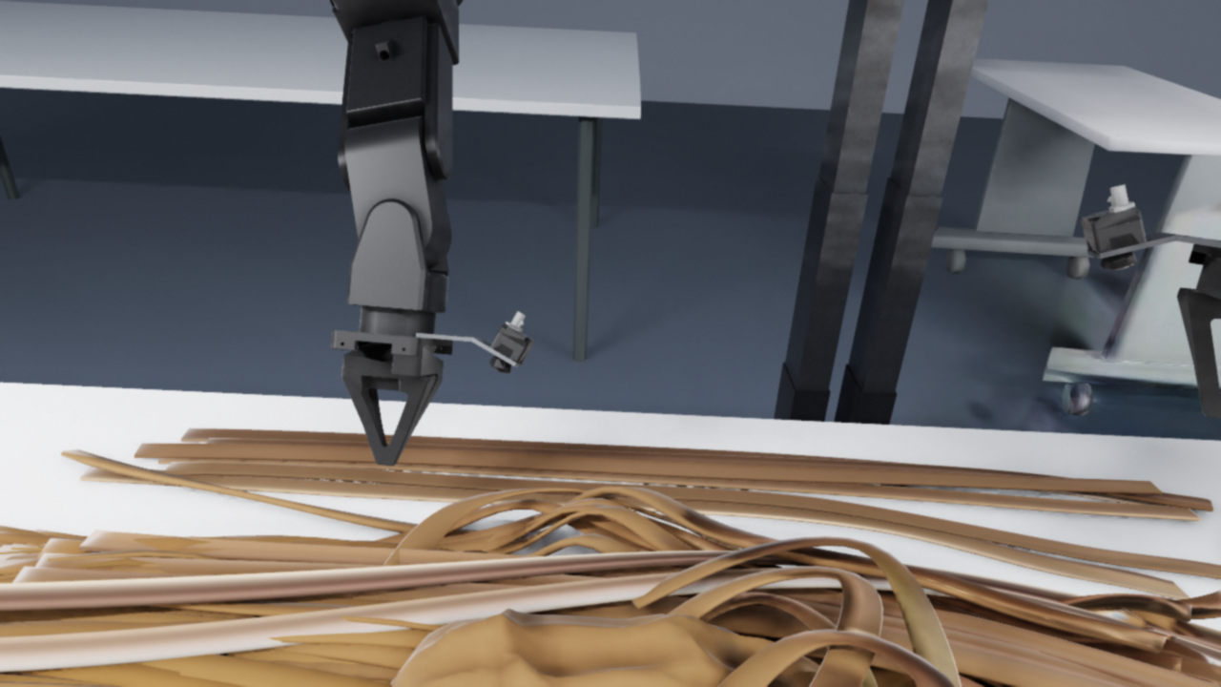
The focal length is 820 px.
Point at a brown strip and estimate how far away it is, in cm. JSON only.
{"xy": [1112, 509], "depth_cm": 70.4}
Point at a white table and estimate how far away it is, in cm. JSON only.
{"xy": [1135, 141], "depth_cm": 191.6}
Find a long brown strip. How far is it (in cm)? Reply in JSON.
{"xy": [1025, 612], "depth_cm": 44.3}
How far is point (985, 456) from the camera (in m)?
0.773
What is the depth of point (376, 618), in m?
0.461
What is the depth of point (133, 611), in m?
0.485
